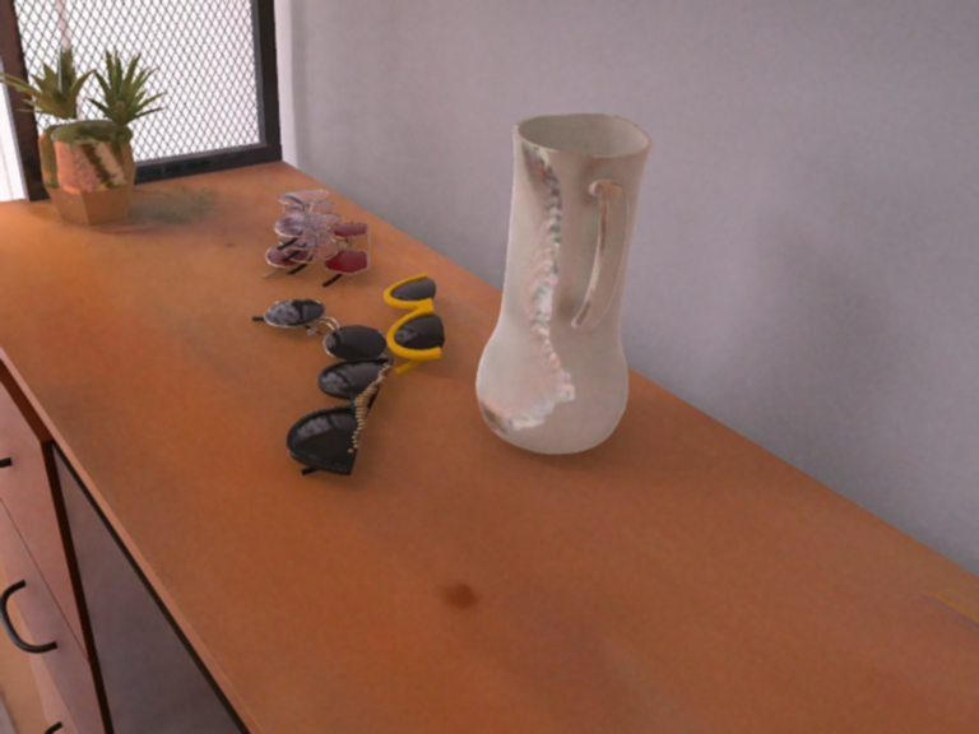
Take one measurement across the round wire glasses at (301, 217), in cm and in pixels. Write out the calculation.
True size: about 4.5 cm
Edges: (274, 222), (323, 214)
Size in the image = sqrt((323 - 274)^2 + (222 - 214)^2) = 50 px
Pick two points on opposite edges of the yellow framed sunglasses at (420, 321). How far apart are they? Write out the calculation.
True size: about 4.1 cm
Edges: (390, 327), (440, 318)
Size in the image = sqrt((440 - 390)^2 + (327 - 318)^2) = 51 px
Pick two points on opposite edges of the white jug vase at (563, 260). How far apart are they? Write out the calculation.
True size: about 22.1 cm
Edges: (545, 453), (578, 113)
Size in the image = sqrt((578 - 545)^2 + (453 - 113)^2) = 342 px
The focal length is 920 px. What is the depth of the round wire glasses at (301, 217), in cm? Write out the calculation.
Distance = focal length * true size / size in the image = 920 * 4.5 / 50 = 82.8 cm
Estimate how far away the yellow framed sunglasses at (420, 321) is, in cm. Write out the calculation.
Distance = focal length * true size / size in the image = 920 * 4.1 / 51 = 74.0 cm
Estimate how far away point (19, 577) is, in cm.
100.4
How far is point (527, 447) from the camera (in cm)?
61.2
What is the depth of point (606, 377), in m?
0.596
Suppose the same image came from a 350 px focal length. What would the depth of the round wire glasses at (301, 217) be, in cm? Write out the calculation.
Distance = focal length * true size / size in the image = 350 * 4.5 / 50 = 31.5 cm
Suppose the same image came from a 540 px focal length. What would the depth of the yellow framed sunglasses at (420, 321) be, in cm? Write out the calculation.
Distance = focal length * true size / size in the image = 540 * 4.1 / 51 = 43.4 cm
